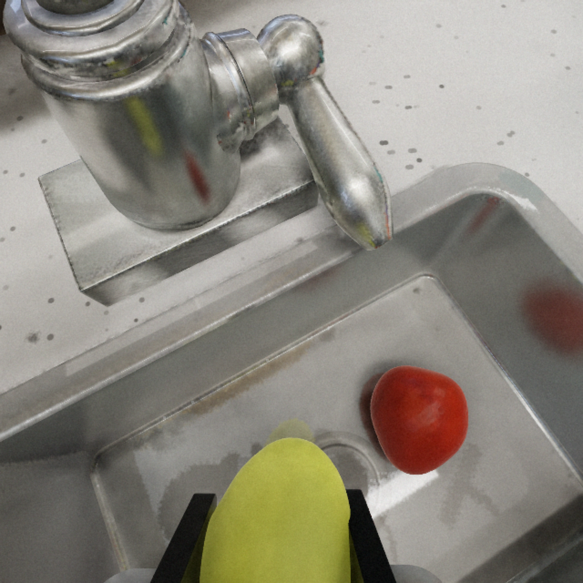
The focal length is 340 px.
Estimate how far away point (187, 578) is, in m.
0.076
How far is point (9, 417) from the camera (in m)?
0.113
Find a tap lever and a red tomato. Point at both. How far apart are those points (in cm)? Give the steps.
Tap lever: at (298, 56), depth ~ 9.7 cm
Red tomato: at (415, 416), depth ~ 14.1 cm
Gap across the image ~ 12.8 cm
Depth gap = 14.1 - 9.7 = 4.4 cm
Total distance = sqrt(gap across the image**2 + depth gap**2) = sqrt(12.8**2 + 4.4**2) = 13.5 cm
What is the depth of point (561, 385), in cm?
15.4
